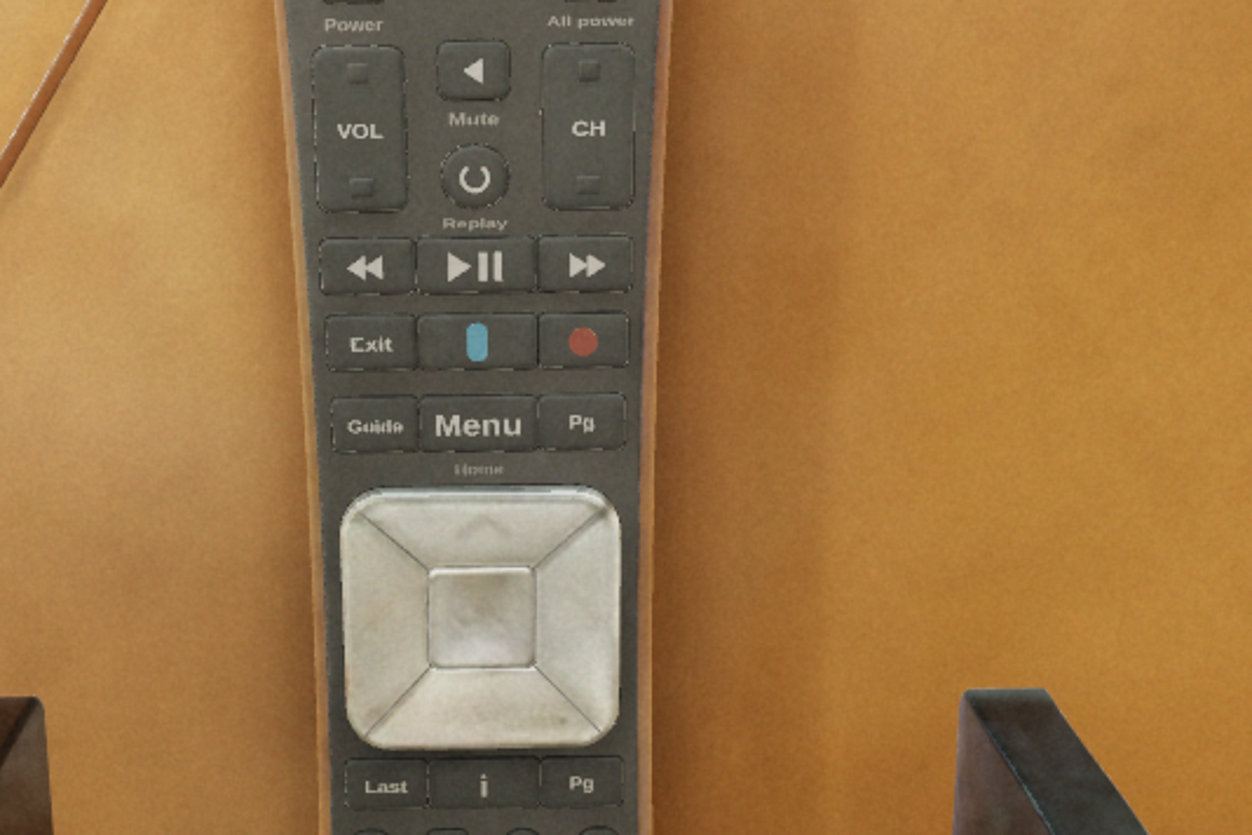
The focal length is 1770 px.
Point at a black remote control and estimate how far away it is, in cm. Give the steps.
Location: (441, 442)
Endpoints: (307, 458), (654, 458)
Apparent span = 654 - 307 = 347 px
Physical span ≈ 4.1 cm
Distance from the camera = focal length × physical span / apparent span = 1770 × 4.1 / 347 = 20.9 cm
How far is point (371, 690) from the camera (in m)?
0.216
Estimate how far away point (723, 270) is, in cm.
23.3
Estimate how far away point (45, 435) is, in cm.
23.8
